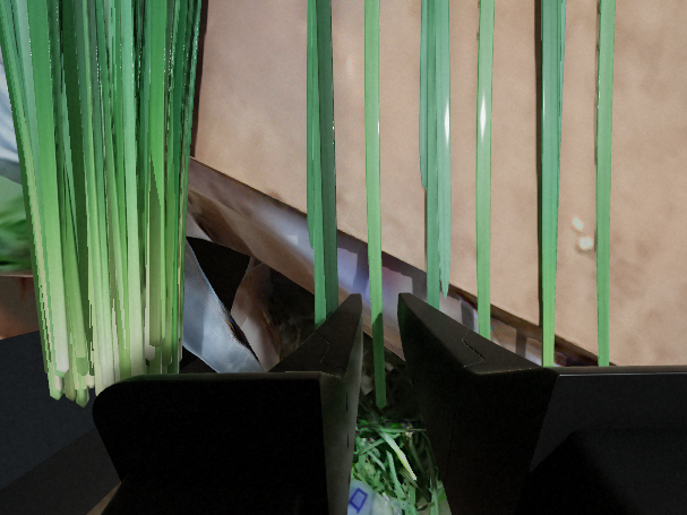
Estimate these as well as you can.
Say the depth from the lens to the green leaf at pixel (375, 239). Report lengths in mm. about 116 millimetres
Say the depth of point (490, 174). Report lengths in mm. about 114 millimetres
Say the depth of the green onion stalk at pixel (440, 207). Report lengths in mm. about 113 millimetres
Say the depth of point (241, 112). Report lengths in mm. about 119 millimetres
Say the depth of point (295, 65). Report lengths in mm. about 117 millimetres
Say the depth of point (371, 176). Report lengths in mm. about 116 millimetres
